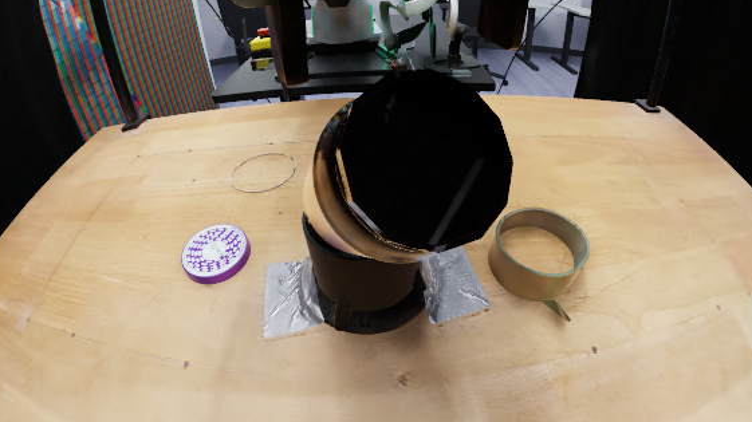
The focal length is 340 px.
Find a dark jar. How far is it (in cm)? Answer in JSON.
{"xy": [402, 156], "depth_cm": 11.0}
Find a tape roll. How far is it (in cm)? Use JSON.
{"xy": [544, 288], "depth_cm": 21.8}
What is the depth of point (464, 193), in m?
0.114
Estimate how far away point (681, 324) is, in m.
0.184
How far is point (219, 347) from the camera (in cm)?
20.8
